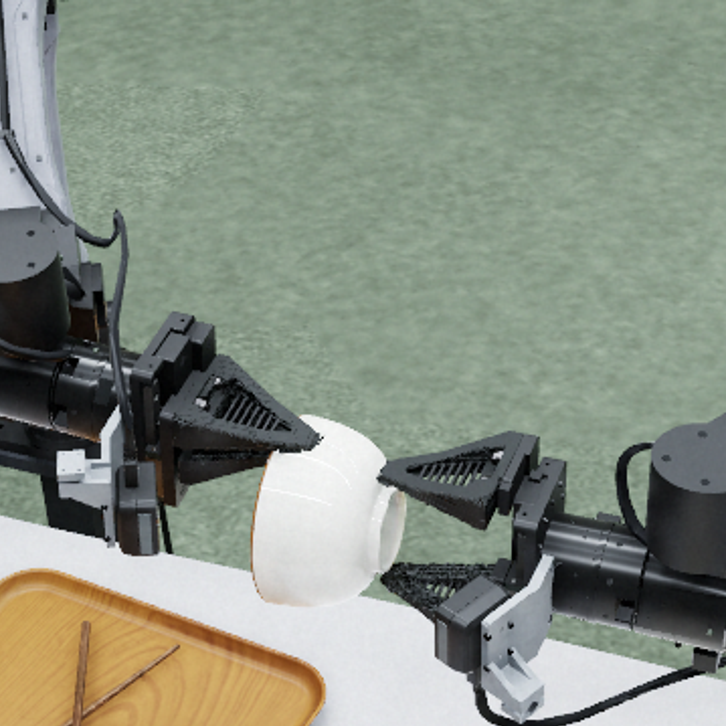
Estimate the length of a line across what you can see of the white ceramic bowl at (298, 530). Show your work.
Actual size: about 10.7 cm
Edges: (311, 606), (347, 427)
Size in pixels = sqrt((347 - 311)^2 + (606 - 427)^2) = 183 px
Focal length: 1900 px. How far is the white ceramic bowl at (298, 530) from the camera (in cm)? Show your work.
Distance from the camera = focal length * actual size / size in pixels = 1900 * 10.7 / 183 = 111.1 cm
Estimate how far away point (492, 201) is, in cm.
287.7
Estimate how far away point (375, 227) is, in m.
2.839
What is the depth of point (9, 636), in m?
1.311
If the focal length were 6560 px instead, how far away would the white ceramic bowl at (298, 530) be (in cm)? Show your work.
Distance from the camera = focal length * actual size / size in pixels = 6560 * 10.7 / 183 = 383.6 cm
